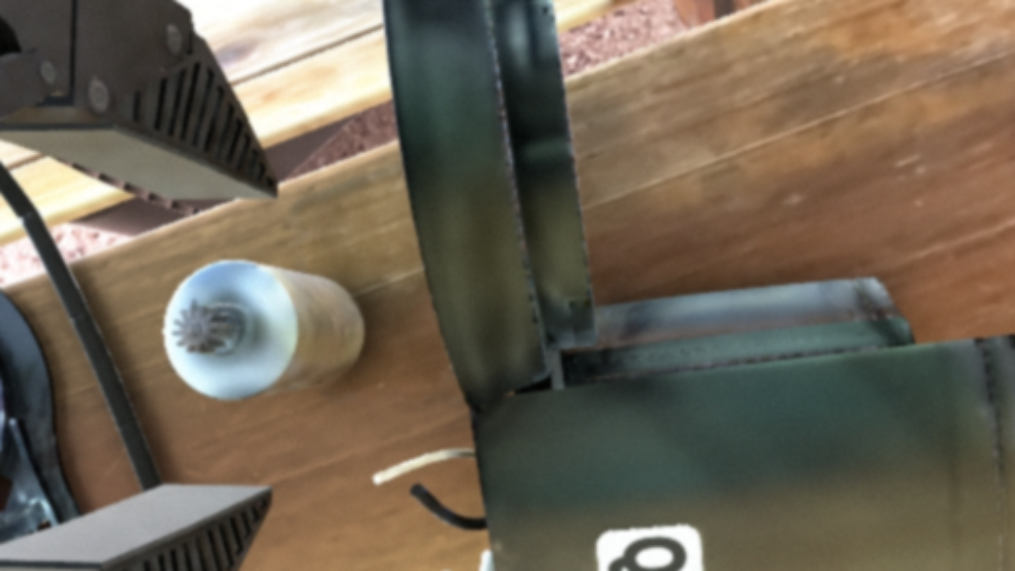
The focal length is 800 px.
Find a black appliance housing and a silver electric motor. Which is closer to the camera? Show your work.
Black appliance housing: pixel (660, 421), depth ~ 16.2 cm
Silver electric motor: pixel (227, 331), depth ~ 19.7 cm
Comparison: 16.2 < 19.7
Closer to the camera: black appliance housing
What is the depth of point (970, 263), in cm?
25.0
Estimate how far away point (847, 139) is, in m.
0.254
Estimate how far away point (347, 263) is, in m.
0.264
